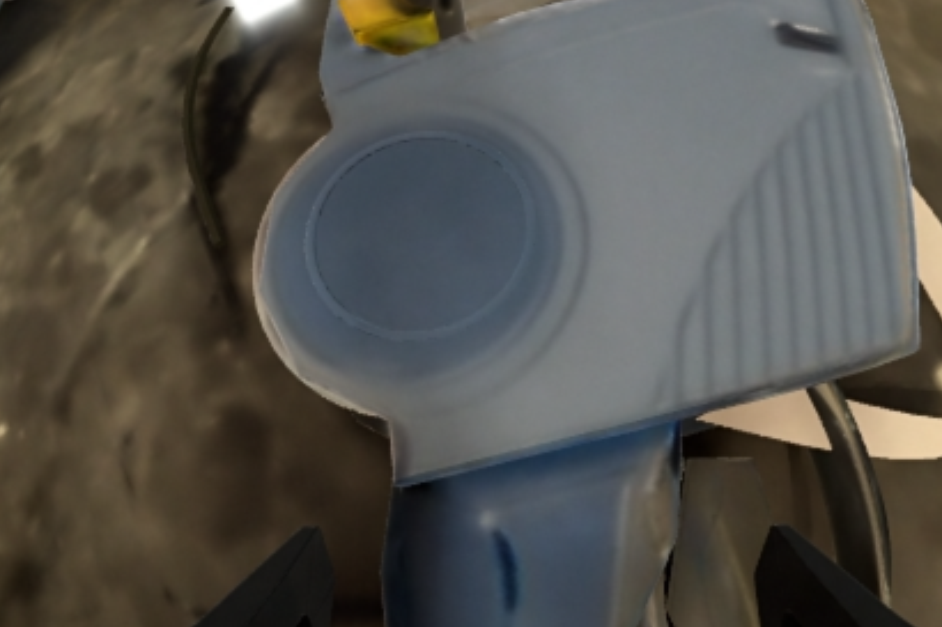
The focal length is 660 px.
Query: What is the lateral distance, with direction, from the gripper tips to the spot at x=729, y=115?
a) right 37mm b) left 37mm
Result: a
Query: Left or right of the claw is the spot at x=901, y=141?
a) right b) left
Result: a
Query: I want to know how far the blue price labeller at pixel x=541, y=90 is from the camera.
a) 122mm b) 57mm
Result: a
Query: From the tips of the fingers, how far forward along the approach axis is the spot at x=616, y=430?
Result: 12mm
